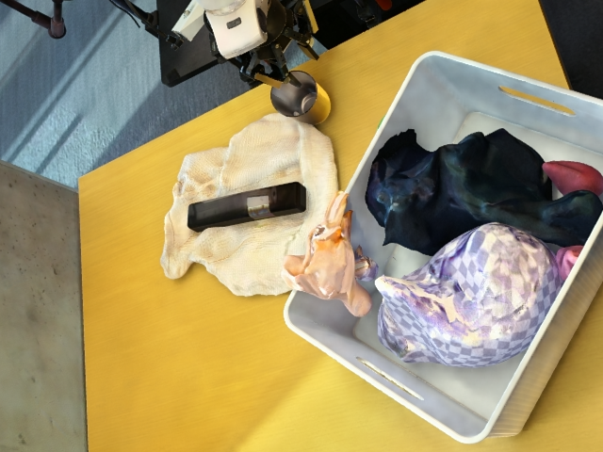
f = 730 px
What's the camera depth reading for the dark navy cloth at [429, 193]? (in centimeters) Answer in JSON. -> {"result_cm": 86.1}
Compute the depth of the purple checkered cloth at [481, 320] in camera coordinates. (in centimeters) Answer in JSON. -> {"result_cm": 83.4}
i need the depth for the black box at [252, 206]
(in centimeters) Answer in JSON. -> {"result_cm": 114.1}
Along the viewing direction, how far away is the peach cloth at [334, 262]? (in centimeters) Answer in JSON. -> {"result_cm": 90.0}
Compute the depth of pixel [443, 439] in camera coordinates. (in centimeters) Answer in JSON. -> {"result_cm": 93.4}
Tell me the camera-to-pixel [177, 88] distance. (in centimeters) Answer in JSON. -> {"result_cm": 246.0}
